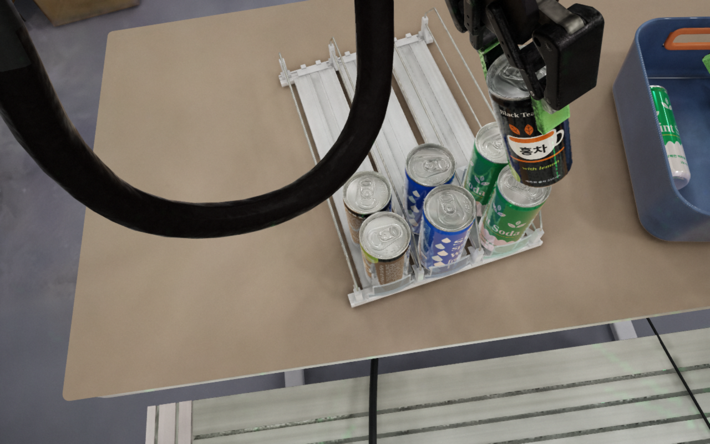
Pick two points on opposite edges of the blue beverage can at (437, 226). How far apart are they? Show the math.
True span ≈ 5.2 cm
Endpoints: (420, 224), (470, 231)
Apparent span = √((470 − 420)² + (231 − 224)²) = 50 px
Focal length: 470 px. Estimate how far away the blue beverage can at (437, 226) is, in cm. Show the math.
Depth = focal length × true span / apparent span = 470 × 5.2 / 50 = 48.9 cm
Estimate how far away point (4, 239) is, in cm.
167.0
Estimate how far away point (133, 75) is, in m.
0.758
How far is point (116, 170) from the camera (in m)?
0.683
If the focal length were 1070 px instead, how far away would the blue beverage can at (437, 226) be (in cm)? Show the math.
Depth = focal length × true span / apparent span = 1070 × 5.2 / 50 = 111.3 cm
